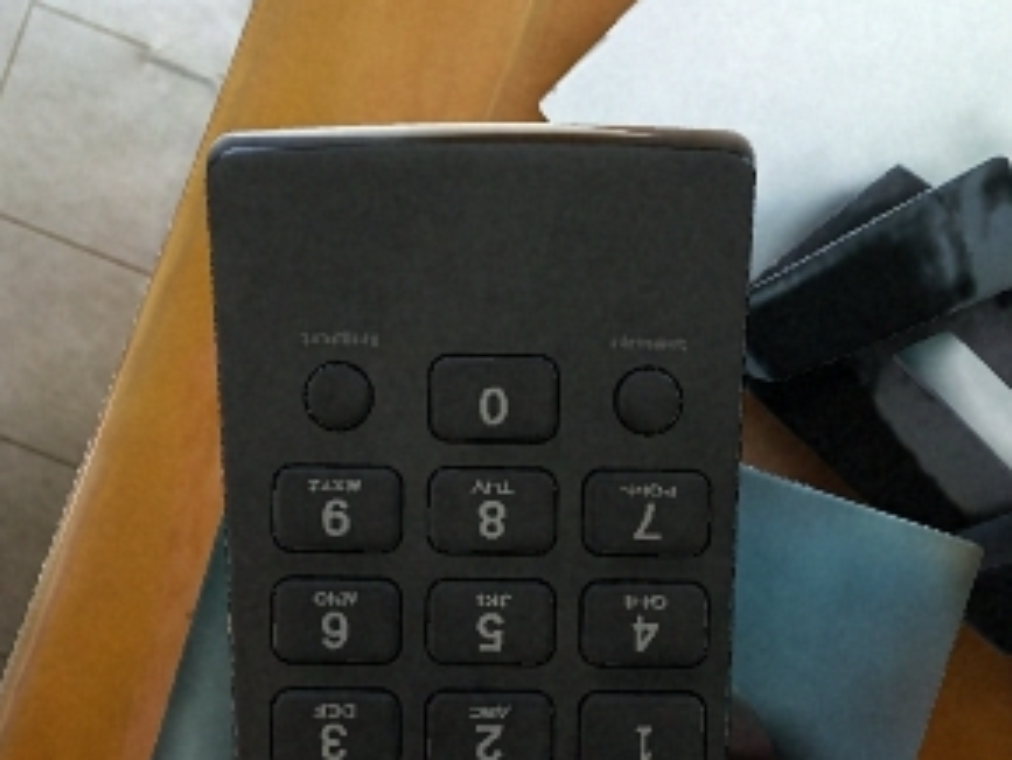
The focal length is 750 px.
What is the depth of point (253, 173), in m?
0.06
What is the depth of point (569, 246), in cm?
6.4
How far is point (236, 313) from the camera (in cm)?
6.3
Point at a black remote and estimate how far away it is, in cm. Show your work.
Location: (520, 516)
Endpoints: (231, 684), (731, 684)
Apparent size = 731 - 231 = 500 px
Real size ≈ 4.3 cm
Distance from the camera = focal length × real size / apparent size = 750 × 4.3 / 500 = 6.5 cm
